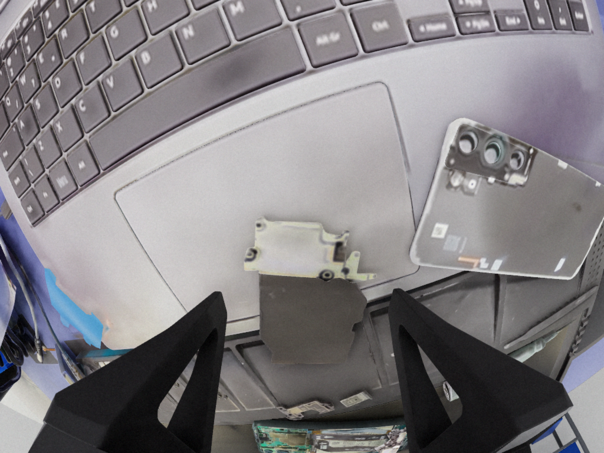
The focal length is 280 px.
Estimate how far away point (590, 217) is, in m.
0.104
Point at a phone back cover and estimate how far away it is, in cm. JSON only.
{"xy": [537, 231], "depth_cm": 10.9}
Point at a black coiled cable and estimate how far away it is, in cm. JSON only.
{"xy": [13, 351], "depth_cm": 17.3}
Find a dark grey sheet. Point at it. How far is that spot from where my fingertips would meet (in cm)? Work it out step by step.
Where the fingertips would meet: at (307, 303), depth ≈ 11.0 cm
Dark grey sheet: at (299, 292), depth ≈ 12.6 cm
Forward = object depth - fingertip depth = 12.6 - 11.0 = 1.6 cm
Right of the fingertips ≈ -0.4 cm
Down from the fingertips ≈ -0.1 cm
Total distance = sqrt(forward^2 + right^2 + down^2) = sqrt(1.6^2 + (-0.4)^2 + (-0.1)^2) = 1.7 cm
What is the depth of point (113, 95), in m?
0.086
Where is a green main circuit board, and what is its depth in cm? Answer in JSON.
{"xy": [278, 445], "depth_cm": 20.1}
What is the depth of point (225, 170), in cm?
10.2
